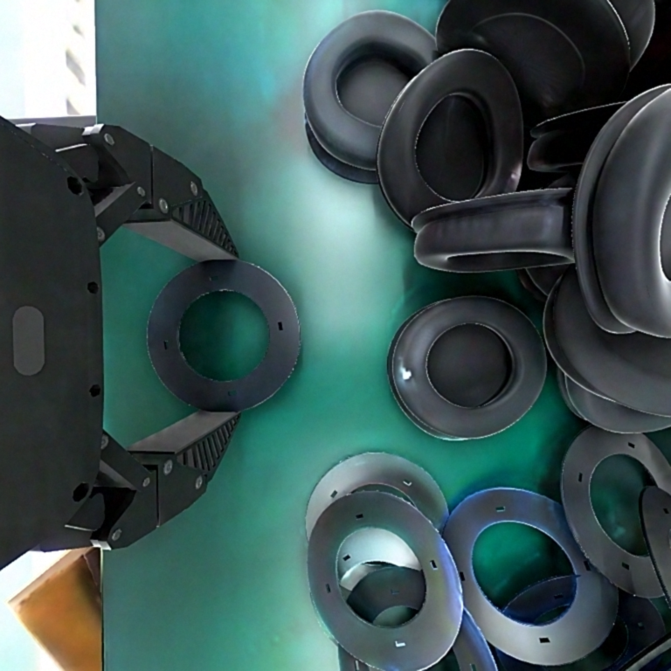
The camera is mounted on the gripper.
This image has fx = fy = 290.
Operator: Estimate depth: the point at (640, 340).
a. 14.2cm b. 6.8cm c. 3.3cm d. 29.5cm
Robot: a
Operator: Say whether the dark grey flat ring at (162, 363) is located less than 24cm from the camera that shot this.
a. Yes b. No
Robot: a
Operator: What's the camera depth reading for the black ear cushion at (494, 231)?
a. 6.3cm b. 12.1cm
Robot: b
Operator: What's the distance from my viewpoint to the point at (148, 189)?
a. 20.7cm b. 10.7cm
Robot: b
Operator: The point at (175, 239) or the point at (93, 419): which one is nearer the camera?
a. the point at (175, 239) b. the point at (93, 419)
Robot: b
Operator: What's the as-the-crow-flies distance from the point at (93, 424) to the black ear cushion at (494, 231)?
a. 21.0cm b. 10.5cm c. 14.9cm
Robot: c
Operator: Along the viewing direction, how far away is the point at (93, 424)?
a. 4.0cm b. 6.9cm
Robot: b
